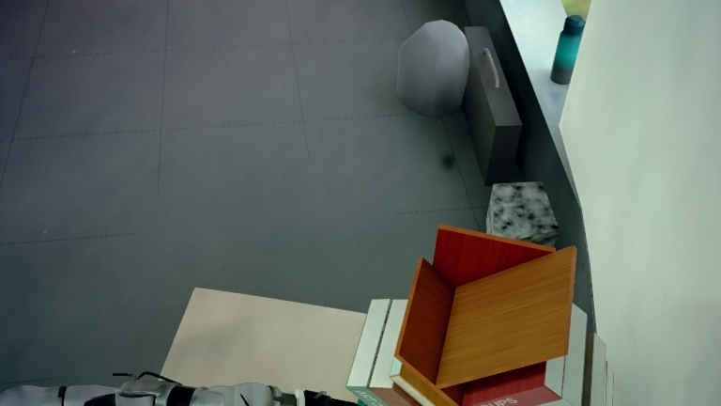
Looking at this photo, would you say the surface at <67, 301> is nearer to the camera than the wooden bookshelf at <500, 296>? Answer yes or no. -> No.
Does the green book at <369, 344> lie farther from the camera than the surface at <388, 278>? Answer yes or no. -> No.
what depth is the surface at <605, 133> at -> 234 centimetres.
